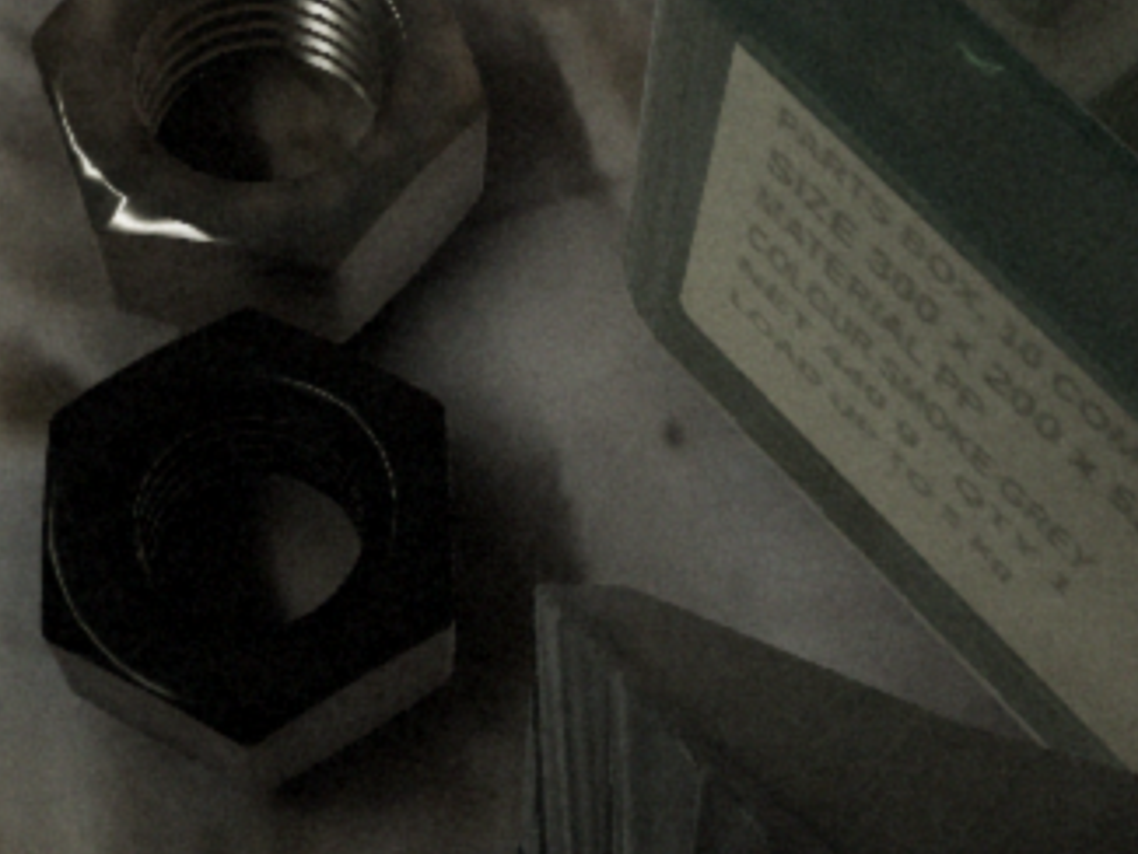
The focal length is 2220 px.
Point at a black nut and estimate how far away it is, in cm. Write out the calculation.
Location: (404, 645)
Opposite edges: (248, 308), (248, 791)
Apparent size = 791 − 308 = 483 px
Actual size ≈ 2.5 cm
Depth = focal length × actual size ÷ apparent size = 2220 × 2.5 ÷ 483 = 11.5 cm
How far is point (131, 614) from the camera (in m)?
0.110
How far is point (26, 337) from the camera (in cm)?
13.1
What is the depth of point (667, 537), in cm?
12.5
